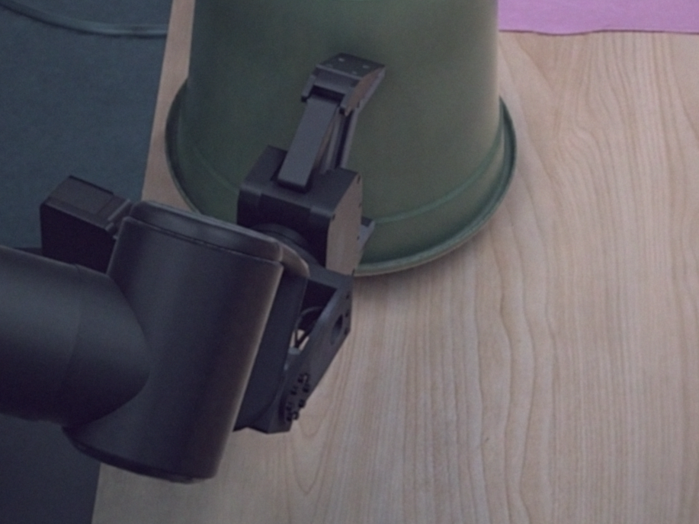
1. how about the point at x=192, y=338, is it farther than 0.53 m from the camera
True or false?
true
2. Distance of the point at x=690, y=182 from the lens, in meters? Answer in a sentence.
Judging by eye, the point at x=690, y=182 is 1.49 m from the camera.
3. Can you tell how far the point at x=672, y=285 is from the camera, in meters? Answer in a sentence.
Measured from the camera, the point at x=672, y=285 is 1.43 m away.
4. What depth would a depth sensor at the camera report for the point at x=418, y=112, in meters? Answer in a sentence.
Relative to the camera, the point at x=418, y=112 sits at a depth of 1.35 m.
5. Camera-to-point at x=511, y=264 range, in meters? Answer in a sentence.
The estimated depth of the point at x=511, y=264 from the camera is 1.45 m.
